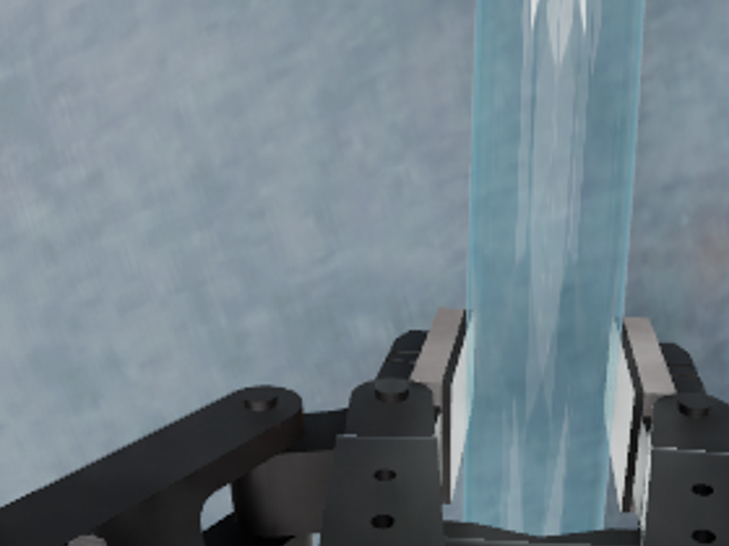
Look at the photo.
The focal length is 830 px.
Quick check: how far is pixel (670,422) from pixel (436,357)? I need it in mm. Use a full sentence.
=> Measured in 3D, the distance from pixel (670,422) to pixel (436,357) is 41 mm.
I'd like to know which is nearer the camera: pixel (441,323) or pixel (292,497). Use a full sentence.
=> In the depth comparison of pixel (441,323) and pixel (292,497), the closer one is pixel (292,497).
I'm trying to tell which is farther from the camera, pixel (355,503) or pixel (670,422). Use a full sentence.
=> Ranking pixel (355,503) and pixel (670,422) by depth, the farther comes out as pixel (670,422).
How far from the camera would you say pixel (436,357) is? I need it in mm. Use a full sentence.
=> Pixel (436,357) has a depth from the camera of 134 mm.
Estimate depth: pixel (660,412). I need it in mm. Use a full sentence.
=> The camera's distance to pixel (660,412) comes out to 110 mm.
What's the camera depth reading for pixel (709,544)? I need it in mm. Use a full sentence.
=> From where the picture was taken, pixel (709,544) is about 72 mm away.
